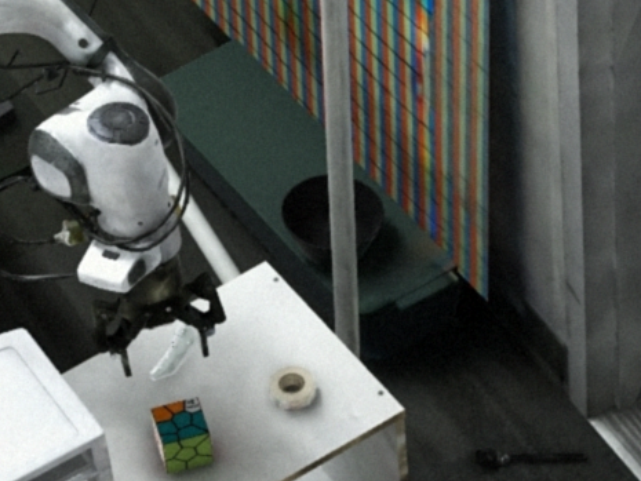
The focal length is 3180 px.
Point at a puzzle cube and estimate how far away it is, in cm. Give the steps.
Pixel: (188, 421)
Endpoints: (174, 402), (190, 468)
Apparent size = √((190 - 174)² + (468 - 402)²) = 68 px
Physical size ≈ 8.0 cm
Depth = focal length · physical size / apparent size = 3180 · 8.0 / 68 = 374.1 cm
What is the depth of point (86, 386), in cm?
385.9
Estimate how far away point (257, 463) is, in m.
3.74
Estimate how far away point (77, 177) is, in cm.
352.7
